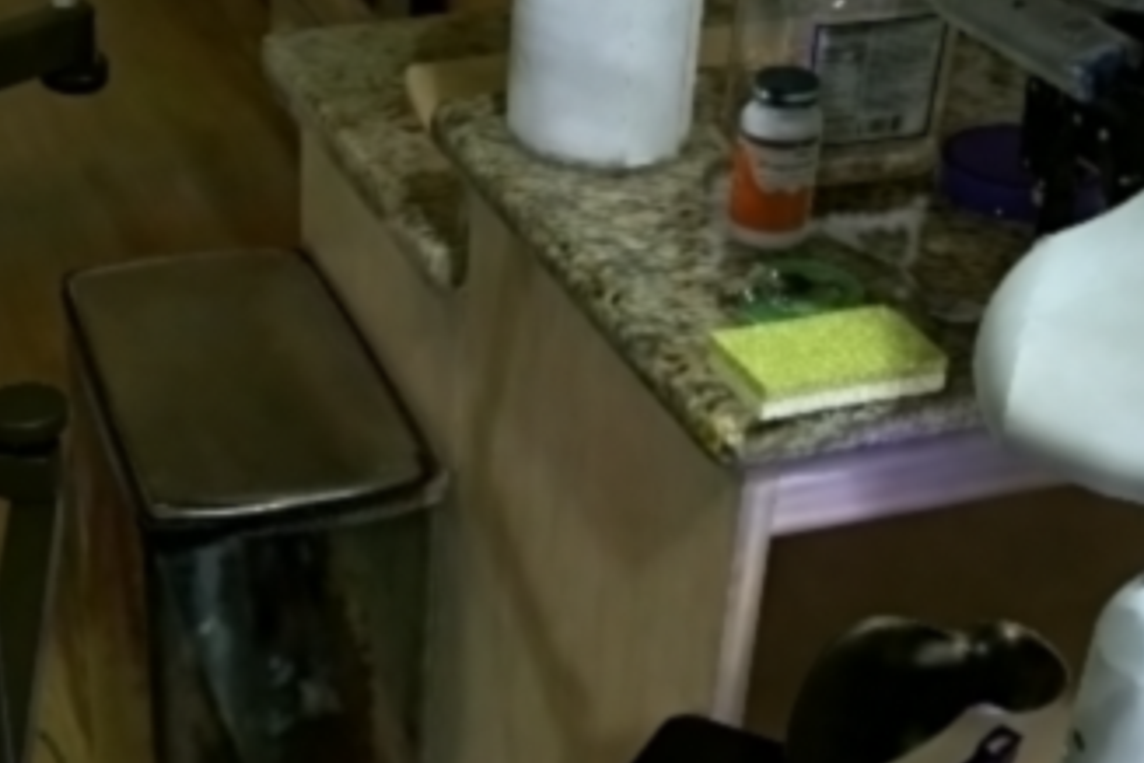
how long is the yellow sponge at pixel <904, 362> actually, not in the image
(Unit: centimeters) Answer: 12.2cm.
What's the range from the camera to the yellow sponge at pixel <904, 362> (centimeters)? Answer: 115.9cm.
